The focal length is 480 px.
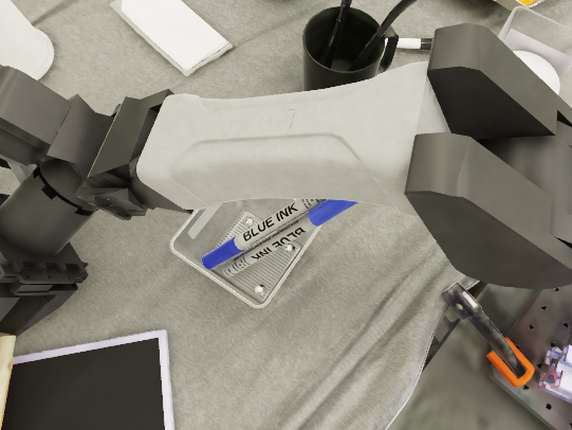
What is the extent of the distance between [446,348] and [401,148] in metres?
0.327

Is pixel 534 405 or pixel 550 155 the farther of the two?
pixel 534 405

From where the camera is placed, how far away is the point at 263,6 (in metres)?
0.617

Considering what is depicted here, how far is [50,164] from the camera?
381 millimetres

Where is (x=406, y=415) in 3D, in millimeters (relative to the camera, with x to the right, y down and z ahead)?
(115, 190, 451)

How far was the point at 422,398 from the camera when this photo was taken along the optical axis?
17.94 inches

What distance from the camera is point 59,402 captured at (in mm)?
449

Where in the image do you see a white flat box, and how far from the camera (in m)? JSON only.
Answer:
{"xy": [199, 38], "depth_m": 0.588}

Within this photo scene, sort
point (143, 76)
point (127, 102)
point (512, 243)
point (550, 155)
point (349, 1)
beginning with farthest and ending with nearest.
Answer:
point (143, 76) > point (349, 1) > point (127, 102) > point (550, 155) > point (512, 243)

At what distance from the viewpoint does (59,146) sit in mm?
339

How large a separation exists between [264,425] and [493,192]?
0.335 metres

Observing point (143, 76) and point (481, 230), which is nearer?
point (481, 230)

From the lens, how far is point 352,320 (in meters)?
0.474

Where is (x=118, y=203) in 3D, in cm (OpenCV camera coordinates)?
(-11.6, -0.8, 34.4)

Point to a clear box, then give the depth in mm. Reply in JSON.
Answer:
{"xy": [563, 50], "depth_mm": 523}

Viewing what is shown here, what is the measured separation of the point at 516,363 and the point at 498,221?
298mm

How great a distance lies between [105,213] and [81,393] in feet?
0.579

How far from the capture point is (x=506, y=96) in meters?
0.218

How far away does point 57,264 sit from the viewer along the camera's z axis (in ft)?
1.359
